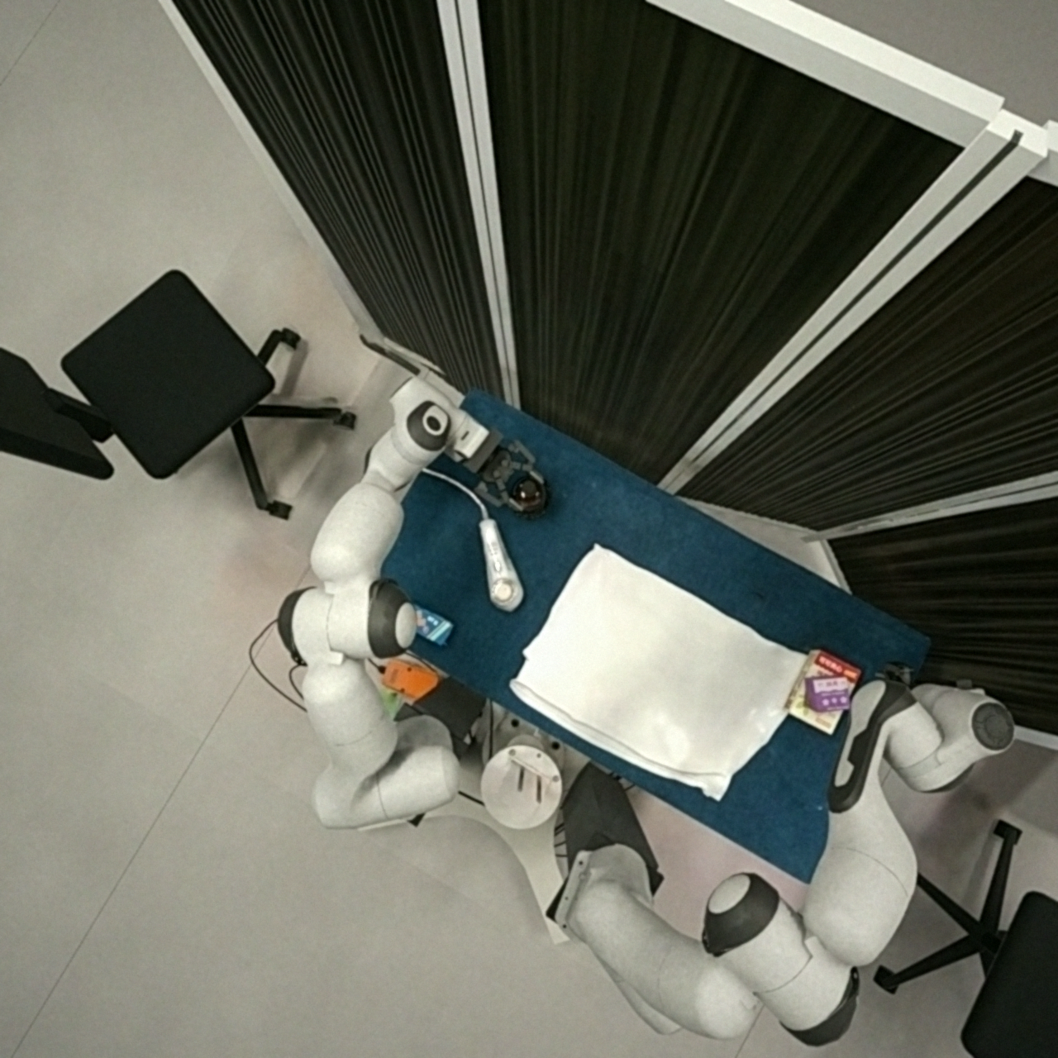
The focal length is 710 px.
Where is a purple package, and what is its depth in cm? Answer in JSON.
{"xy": [832, 695], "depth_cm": 147.4}
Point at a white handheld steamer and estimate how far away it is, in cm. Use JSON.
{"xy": [496, 561], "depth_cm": 151.7}
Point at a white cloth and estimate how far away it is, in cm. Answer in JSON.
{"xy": [701, 666], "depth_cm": 156.5}
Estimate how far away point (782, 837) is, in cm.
153.0
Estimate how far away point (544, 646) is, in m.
1.571
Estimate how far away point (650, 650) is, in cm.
157.0
